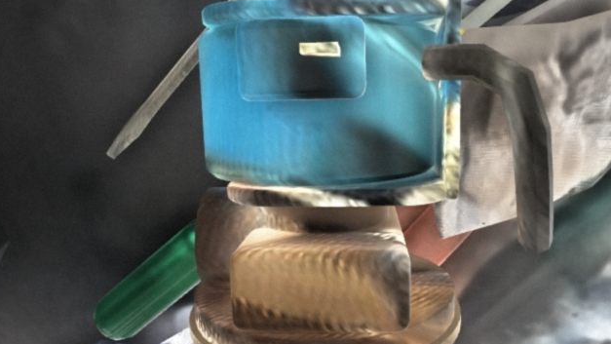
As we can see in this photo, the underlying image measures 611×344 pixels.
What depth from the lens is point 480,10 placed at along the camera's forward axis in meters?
0.164

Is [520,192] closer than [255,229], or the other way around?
[520,192]

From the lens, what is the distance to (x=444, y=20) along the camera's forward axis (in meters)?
0.069

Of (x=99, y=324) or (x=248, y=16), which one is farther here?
(x=99, y=324)

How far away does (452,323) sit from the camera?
8.1cm

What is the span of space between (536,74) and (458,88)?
0.300 feet

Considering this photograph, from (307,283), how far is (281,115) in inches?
0.93

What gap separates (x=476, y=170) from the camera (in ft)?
0.514

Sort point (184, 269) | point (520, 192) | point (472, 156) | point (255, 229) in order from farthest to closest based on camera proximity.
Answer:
point (184, 269), point (472, 156), point (255, 229), point (520, 192)

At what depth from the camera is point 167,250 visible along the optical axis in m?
0.193

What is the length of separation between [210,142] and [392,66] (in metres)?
0.031

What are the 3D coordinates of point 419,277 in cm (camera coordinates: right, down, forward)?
(2.2, 2.0, 9.1)

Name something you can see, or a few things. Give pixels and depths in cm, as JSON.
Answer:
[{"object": "green screwdriver", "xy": [146, 296], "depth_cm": 19.4}]

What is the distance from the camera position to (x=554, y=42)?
144 millimetres

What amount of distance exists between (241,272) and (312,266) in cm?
1.0

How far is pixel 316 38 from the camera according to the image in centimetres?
5.9

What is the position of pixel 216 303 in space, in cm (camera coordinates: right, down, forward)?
(-1.5, 2.2, 8.3)

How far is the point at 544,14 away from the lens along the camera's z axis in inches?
6.03
